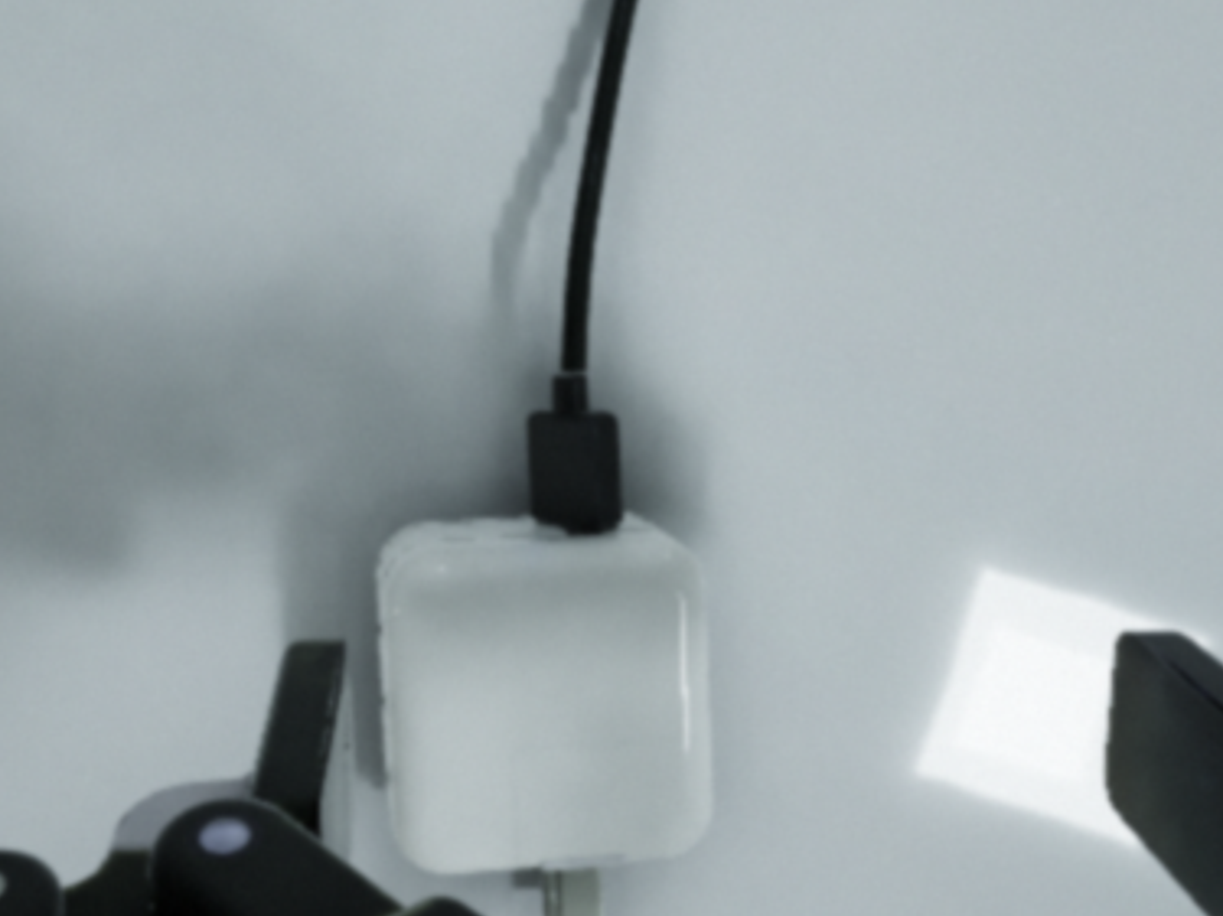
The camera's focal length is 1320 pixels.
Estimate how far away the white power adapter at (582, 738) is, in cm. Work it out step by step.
True span: about 4.5 cm
Edge pixels: (384, 747), (710, 733)
Span in pixels = sqrt((710 - 384)^2 + (747 - 733)^2) = 326 px
Depth = focal length * true span / span in pixels = 1320 * 4.5 / 326 = 18.2 cm
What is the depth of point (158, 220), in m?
0.203
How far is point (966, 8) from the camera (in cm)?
21.3
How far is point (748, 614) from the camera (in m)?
0.210
